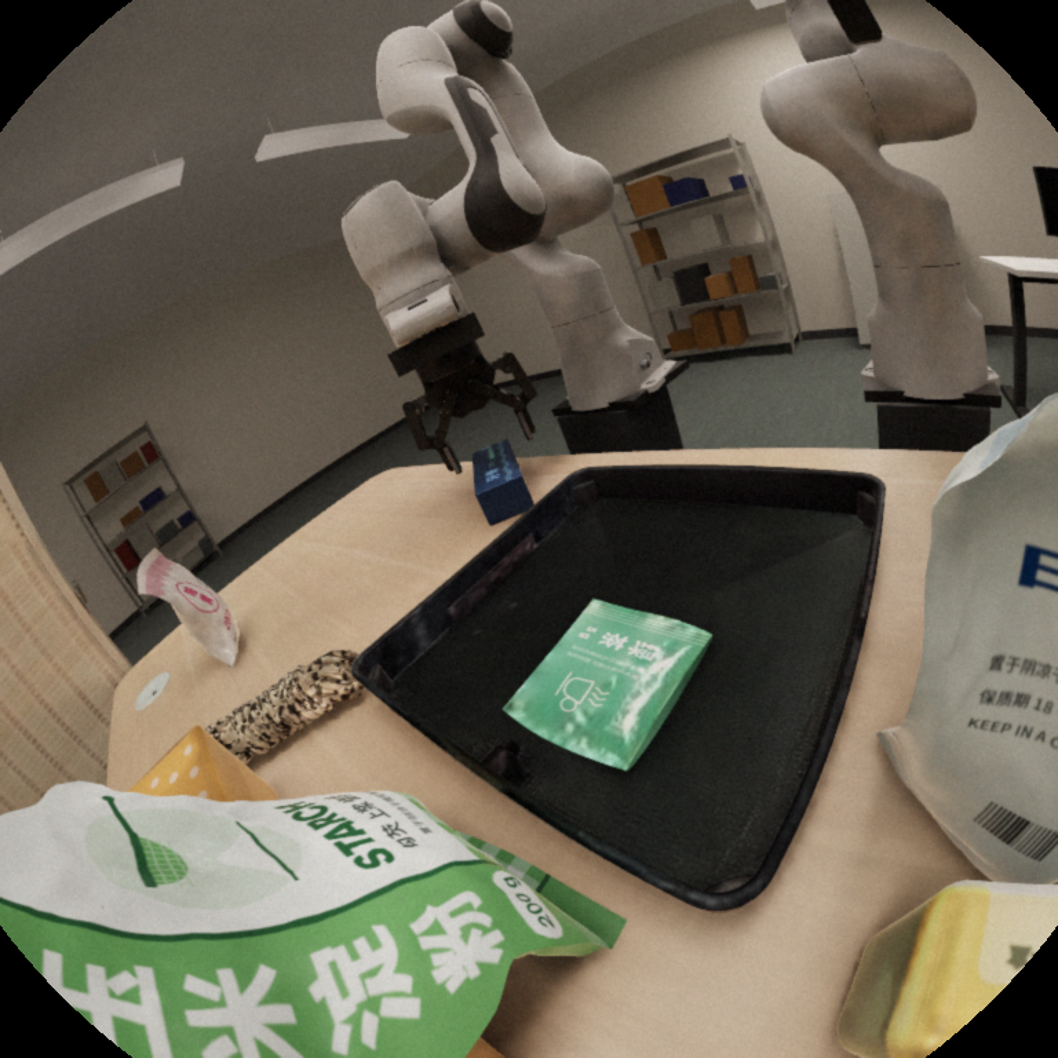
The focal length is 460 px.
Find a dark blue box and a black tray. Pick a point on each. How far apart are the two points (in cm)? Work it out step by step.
Dark blue box: pixel (503, 500), depth ≈ 46.7 cm
Black tray: pixel (722, 791), depth ≈ 15.9 cm
Gap in the image plane ≈ 17.8 cm
Depth gap = 46.7 − 15.9 = 30.8 cm
Straight-line distance = √(gap in the image plane² + depth gap²) = √(17.8² + 30.8²) = 35.6 cm
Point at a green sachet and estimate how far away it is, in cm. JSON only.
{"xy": [586, 690], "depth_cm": 23.2}
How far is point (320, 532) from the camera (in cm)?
71.8
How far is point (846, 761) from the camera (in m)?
0.146
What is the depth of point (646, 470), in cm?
37.4
